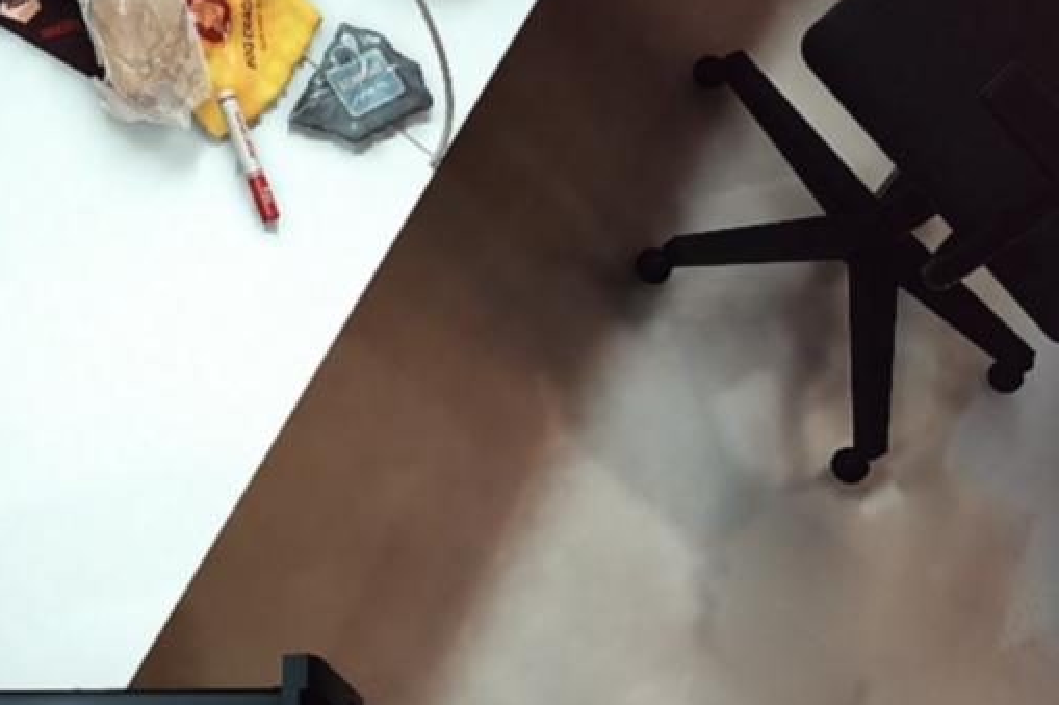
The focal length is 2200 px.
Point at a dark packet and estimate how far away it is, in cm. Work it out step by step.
Pixel: (385, 92)
Endpoints: (318, 69), (405, 117)
Apparent size = √((405 - 318)² + (117 - 69)²) = 99 px
Real size ≈ 8.6 cm
Distance from the camera = focal length · real size / apparent size = 2200 · 8.6 / 99 = 191.1 cm
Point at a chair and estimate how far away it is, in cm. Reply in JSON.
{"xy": [987, 75], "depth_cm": 268.2}
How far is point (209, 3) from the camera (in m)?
1.80
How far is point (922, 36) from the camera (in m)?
2.65
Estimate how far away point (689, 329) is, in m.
2.98
